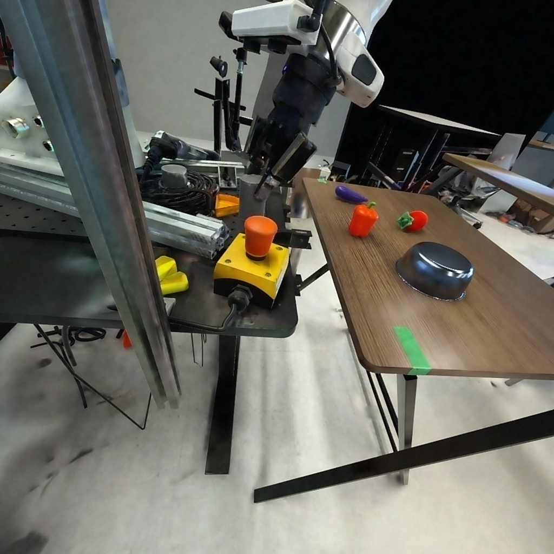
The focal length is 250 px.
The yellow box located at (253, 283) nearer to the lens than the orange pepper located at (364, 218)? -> Yes
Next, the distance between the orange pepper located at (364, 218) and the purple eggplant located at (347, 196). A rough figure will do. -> 19 centimeters
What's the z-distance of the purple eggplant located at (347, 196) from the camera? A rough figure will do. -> 64 centimeters
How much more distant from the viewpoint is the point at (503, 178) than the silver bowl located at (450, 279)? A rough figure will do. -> 19 centimeters
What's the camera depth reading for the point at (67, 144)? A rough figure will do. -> 13 centimeters
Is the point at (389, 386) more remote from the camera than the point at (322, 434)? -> Yes
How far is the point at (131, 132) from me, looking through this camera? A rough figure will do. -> 40 centimeters
